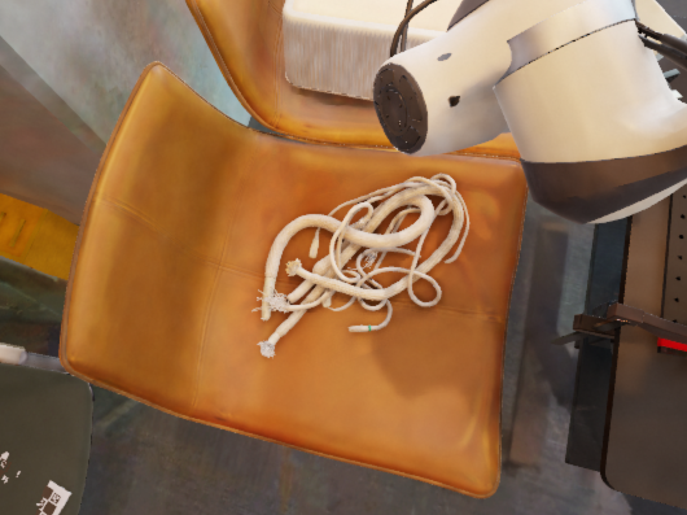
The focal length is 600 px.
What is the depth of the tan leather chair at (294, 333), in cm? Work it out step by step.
Physical size ≈ 43.1 cm
Endpoints: (265, 440), (346, 145)
Size in the image = sqrt((346 - 265)^2 + (440 - 145)^2) = 306 px
Depth = focal length * physical size / size in the image = 600 * 43.1 / 306 = 84.5 cm
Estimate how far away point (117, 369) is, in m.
0.65
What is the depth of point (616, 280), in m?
1.32
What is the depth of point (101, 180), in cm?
64.1
